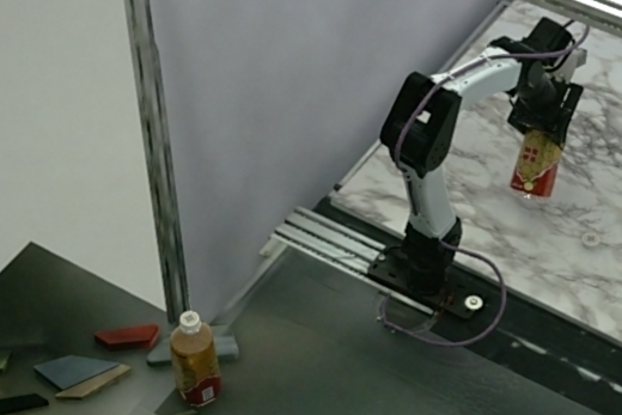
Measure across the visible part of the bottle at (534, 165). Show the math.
True size ≈ 7.3 cm
Edges: (516, 160), (557, 172)
Apparent size = sqrt((557 - 516)^2 + (172 - 160)^2) = 43 px
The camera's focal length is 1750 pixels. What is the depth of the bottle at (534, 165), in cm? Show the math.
Distance = focal length * true size / apparent size = 1750 * 7.3 / 43 = 297.1 cm
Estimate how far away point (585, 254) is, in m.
2.982
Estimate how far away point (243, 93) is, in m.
2.782
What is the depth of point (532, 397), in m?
2.780
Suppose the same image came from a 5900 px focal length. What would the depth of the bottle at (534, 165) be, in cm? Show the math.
Distance = focal length * true size / apparent size = 5900 * 7.3 / 43 = 1001.6 cm
